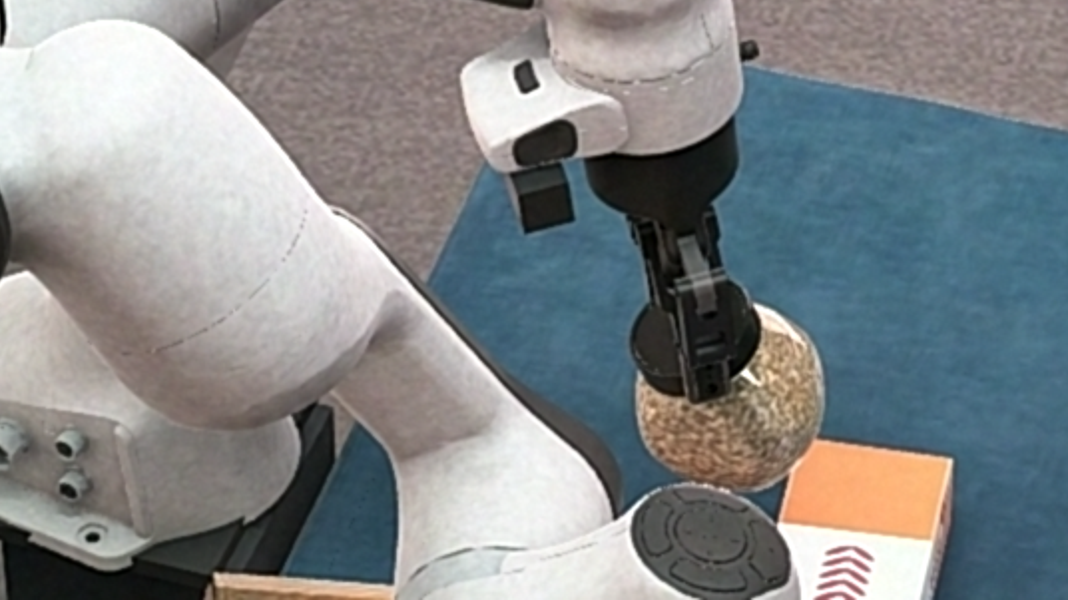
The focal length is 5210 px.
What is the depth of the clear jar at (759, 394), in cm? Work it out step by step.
True span ≈ 9.6 cm
Opposite edges: (656, 458), (818, 358)
Span in pixels = √((818 - 656)² + (458 - 358)²) = 190 px
Depth = focal length · true span / span in pixels = 5210 · 9.6 / 190 = 263.2 cm
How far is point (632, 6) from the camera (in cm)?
239.8
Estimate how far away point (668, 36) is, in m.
2.419
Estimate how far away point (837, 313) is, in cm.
297.9
